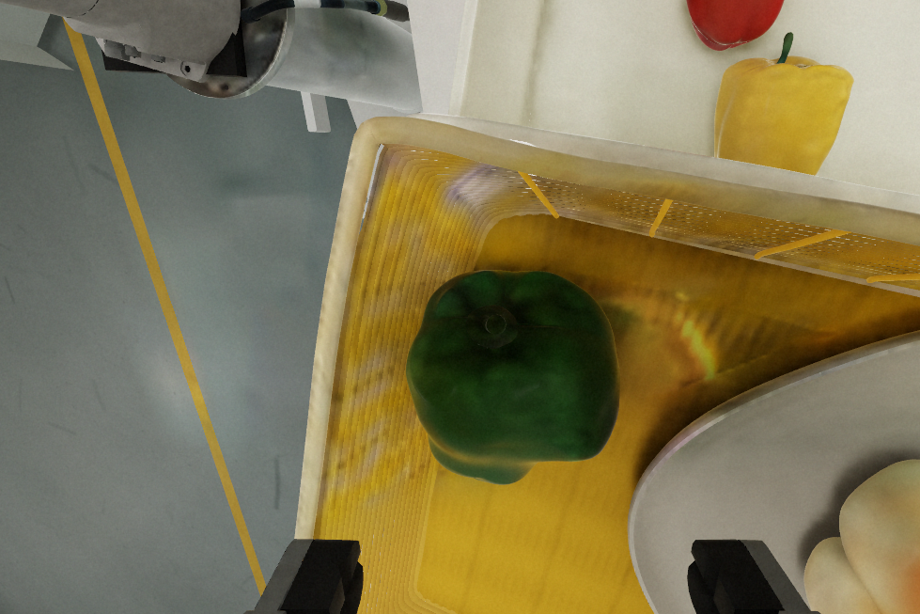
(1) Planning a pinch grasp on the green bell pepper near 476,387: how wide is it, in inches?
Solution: about 3.0 in
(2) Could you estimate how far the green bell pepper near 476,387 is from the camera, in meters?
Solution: about 0.134 m
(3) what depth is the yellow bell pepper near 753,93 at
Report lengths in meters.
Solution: about 0.256 m
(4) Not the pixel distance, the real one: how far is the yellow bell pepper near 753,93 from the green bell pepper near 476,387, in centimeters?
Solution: about 24.8 cm
